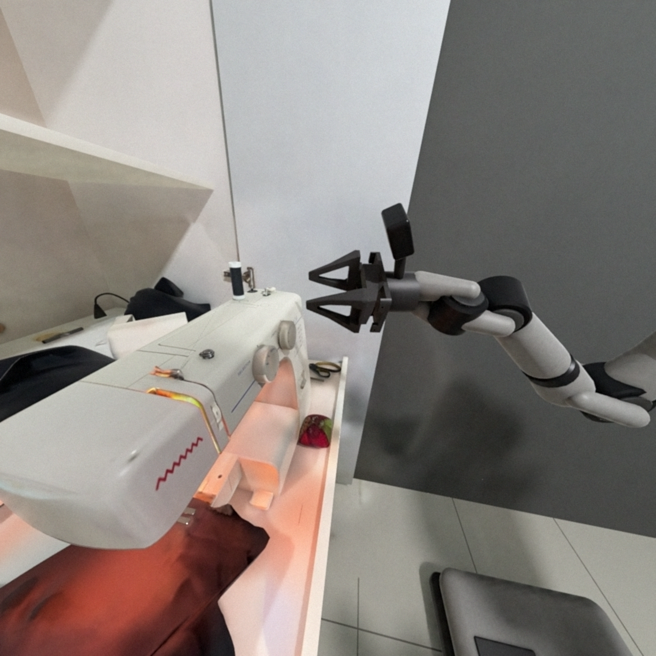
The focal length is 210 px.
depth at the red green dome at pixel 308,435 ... 0.41 m.
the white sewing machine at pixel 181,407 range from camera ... 0.15 m.
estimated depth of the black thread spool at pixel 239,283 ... 0.33 m.
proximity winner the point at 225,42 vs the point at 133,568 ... The point at 133,568.
